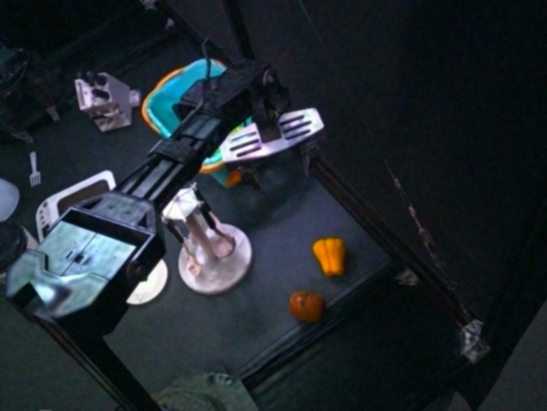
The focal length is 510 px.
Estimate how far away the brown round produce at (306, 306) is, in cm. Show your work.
True size ≈ 6.0 cm
Endpoints: (288, 303), (325, 309)
Size in pixels = √((325 - 288)² + (309 - 303)²) = 37 px
Depth = focal length · true size / size in pixels = 510 · 6.0 / 37 = 82.7 cm
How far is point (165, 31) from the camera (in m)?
1.29
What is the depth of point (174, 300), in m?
0.90
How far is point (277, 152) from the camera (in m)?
0.72
